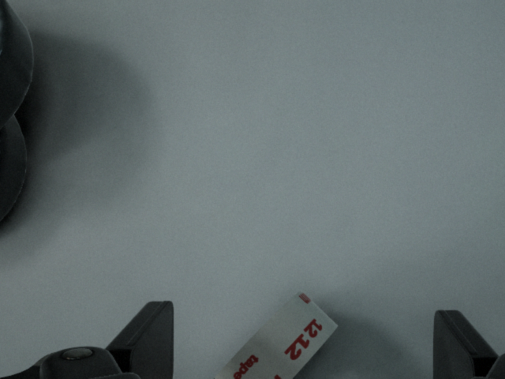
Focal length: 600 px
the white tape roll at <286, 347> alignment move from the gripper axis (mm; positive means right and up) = (-5, -5)
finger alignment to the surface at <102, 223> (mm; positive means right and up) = (-73, 22)
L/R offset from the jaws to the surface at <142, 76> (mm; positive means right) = -62
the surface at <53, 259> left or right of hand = left
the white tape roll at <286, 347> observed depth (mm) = 164
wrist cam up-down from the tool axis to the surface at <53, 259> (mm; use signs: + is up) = 9
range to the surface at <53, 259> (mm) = 218
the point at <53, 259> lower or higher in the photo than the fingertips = higher
